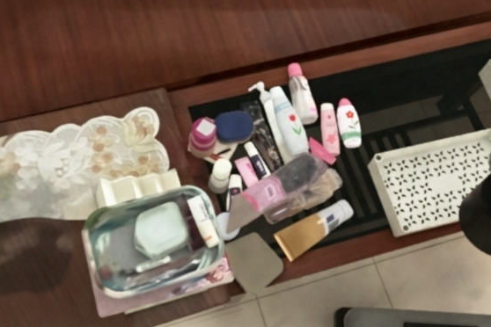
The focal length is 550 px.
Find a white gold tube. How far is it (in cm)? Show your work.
Location: (297, 239)
Endpoints: (282, 247), (348, 203)
Span in pixels = √((348 − 282)² + (247 − 203)²) = 79 px
Actual span ≈ 17.6 cm
Distance from the camera = focal length × actual span / span in pixels = 550 × 17.6 / 79 = 122.5 cm
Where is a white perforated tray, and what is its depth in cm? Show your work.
Location: (486, 140)
Endpoints: (433, 141), (451, 222)
Span in pixels = √((451 − 433)² + (222 − 141)²) = 83 px
Actual span ≈ 19.0 cm
Distance from the camera = focal length × actual span / span in pixels = 550 × 19.0 / 83 = 125.9 cm
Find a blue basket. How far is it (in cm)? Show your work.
Location: (179, 234)
Endpoints: (89, 258), (218, 225)
Span in pixels = √((218 − 89)² + (258 − 225)²) = 133 px
Actual span ≈ 22.2 cm
Distance from the camera = focal length × actual span / span in pixels = 550 × 22.2 / 133 = 91.8 cm
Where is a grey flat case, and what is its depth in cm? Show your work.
Location: (242, 251)
Endpoints: (233, 241), (269, 282)
Span in pixels = √((269 − 233)² + (282 − 241)²) = 55 px
Actual span ≈ 11.7 cm
Distance from the camera = focal length × actual span / span in pixels = 550 × 11.7 / 55 = 117.0 cm
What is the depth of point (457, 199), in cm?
127.9
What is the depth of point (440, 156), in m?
1.314
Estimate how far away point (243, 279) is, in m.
1.176
